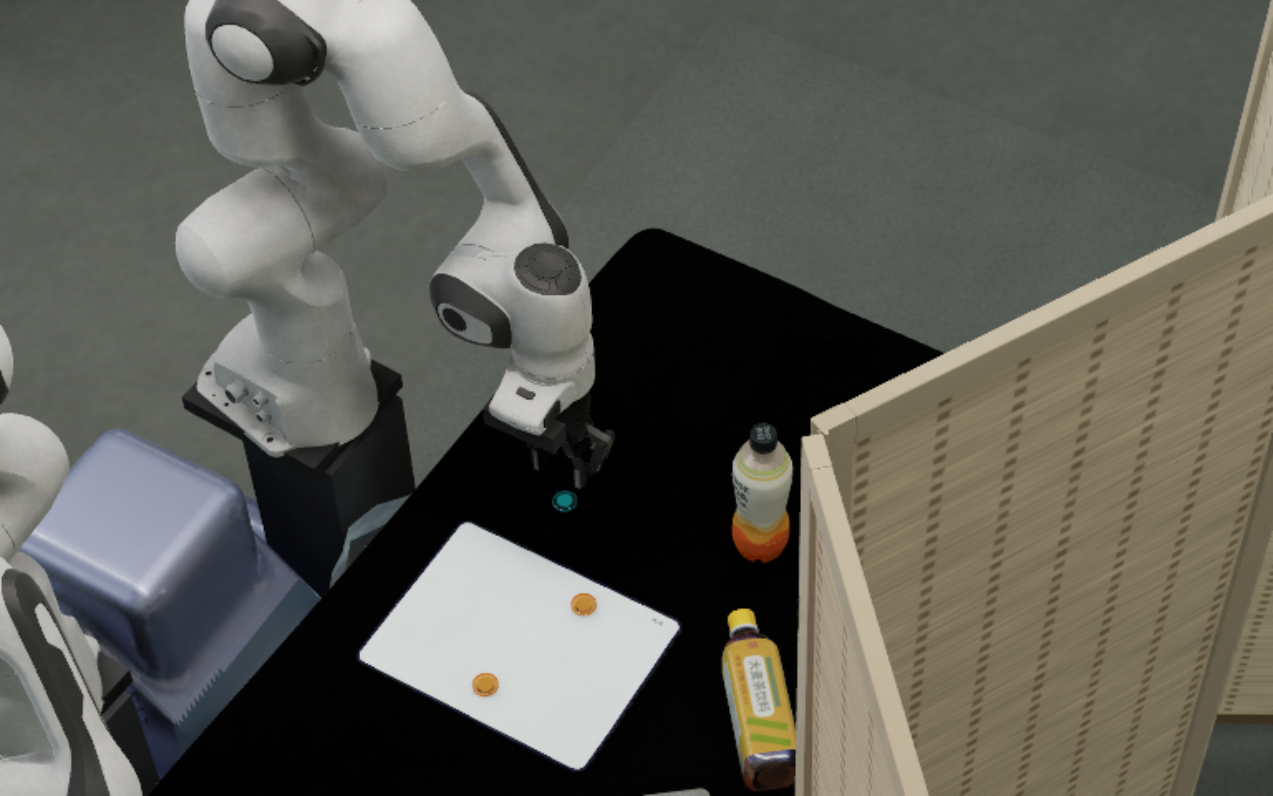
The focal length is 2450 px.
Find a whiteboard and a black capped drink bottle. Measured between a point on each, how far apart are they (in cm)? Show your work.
Whiteboard: at (496, 619), depth ~ 275.5 cm
Black capped drink bottle: at (764, 536), depth ~ 275.0 cm
Gap in the image plane ~ 31.6 cm
Depth gap = 275.5 - 275.0 = 0.5 cm
Total distance = sqrt(gap in the image plane**2 + depth gap**2) = sqrt(31.6**2 + 0.5**2) = 31.6 cm
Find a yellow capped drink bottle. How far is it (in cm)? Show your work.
Location: (774, 730)
Opposite edges: (743, 623), (776, 789)
Size in pixels = sqrt((776 - 743)**2 + (789 - 623)**2) = 169 px
Real size ~ 19.2 cm
Depth = focal length * real size / size in pixels = 2450 * 19.2 / 169 = 278.3 cm
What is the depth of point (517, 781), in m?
2.627
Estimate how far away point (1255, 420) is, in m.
2.043
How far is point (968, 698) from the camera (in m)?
2.118
